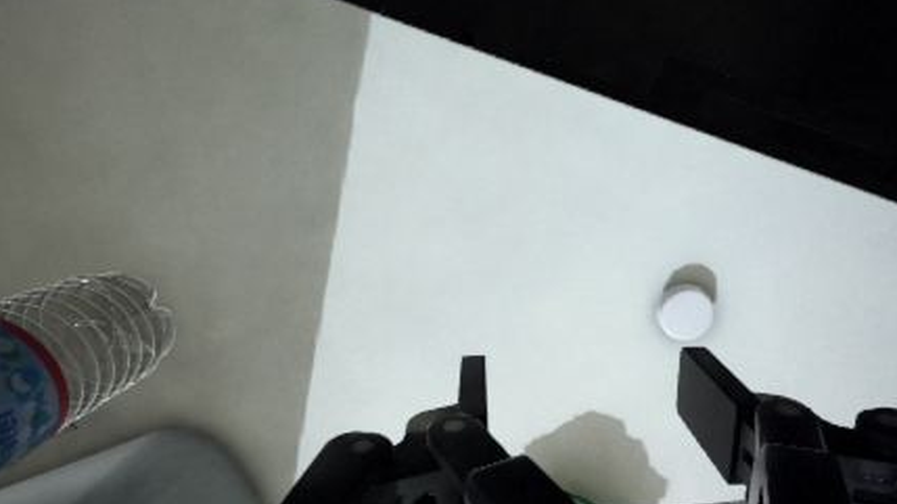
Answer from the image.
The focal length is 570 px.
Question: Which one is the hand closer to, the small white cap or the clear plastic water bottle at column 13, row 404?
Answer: the small white cap

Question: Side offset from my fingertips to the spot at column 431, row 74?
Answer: 5.2 cm to the left

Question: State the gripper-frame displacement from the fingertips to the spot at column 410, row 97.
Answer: 6.2 cm to the left, 8.4 cm up, 14.9 cm forward

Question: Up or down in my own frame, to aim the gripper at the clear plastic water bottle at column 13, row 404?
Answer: down

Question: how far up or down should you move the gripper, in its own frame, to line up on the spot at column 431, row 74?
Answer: 9.5 cm up

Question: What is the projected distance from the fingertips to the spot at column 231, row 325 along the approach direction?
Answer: ~15.4 cm

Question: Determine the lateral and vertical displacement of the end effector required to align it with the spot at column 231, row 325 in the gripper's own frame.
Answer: 17.1 cm to the left, 3.8 cm down

